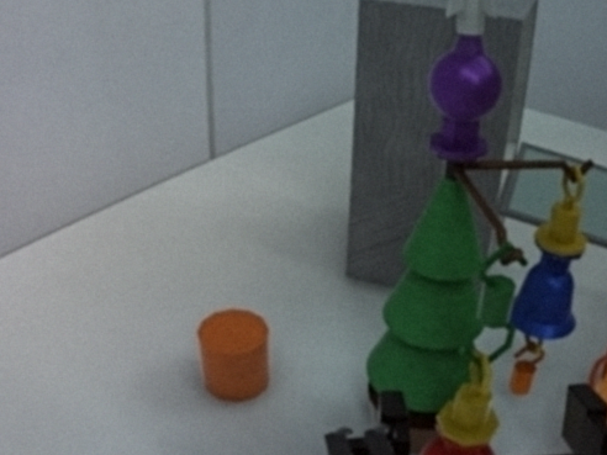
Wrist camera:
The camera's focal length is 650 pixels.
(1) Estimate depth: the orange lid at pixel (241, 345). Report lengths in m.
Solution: 0.370 m
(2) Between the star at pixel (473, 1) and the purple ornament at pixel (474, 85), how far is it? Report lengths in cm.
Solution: 3.4 cm
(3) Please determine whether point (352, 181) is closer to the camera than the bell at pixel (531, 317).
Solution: No
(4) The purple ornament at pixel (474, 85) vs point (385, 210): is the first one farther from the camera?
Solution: No
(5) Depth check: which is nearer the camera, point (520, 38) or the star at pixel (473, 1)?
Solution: The star at pixel (473, 1)
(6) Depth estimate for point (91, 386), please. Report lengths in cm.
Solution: 39.2 cm
